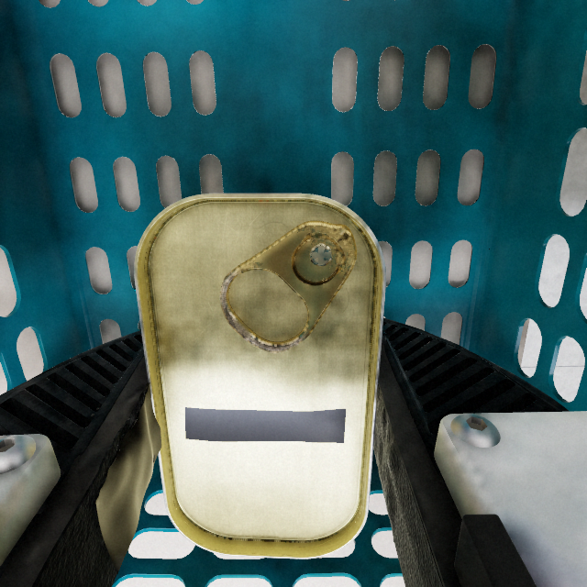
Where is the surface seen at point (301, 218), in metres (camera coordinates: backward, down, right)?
(-0.081, -0.016, 0.002)

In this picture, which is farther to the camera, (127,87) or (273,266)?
(127,87)

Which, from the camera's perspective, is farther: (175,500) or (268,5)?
(268,5)

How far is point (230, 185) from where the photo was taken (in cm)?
15.9

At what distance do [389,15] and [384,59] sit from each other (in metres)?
0.014

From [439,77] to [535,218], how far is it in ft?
0.221

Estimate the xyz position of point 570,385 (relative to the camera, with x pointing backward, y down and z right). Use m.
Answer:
(-1.011, 0.250, 0.751)

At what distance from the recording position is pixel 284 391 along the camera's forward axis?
9.3cm

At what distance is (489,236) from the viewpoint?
0.163 meters

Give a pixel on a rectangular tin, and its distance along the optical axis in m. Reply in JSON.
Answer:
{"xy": [252, 373], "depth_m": 0.092}

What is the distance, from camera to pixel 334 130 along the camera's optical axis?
15.3cm

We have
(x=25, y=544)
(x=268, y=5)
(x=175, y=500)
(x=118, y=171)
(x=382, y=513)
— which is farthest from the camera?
(x=382, y=513)

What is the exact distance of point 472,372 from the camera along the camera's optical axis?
0.090 meters

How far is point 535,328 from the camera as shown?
96.0 centimetres

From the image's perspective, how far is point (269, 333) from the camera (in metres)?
0.089

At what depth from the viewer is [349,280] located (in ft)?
0.279

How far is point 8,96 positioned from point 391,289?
6.64 inches

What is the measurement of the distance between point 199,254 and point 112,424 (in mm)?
40
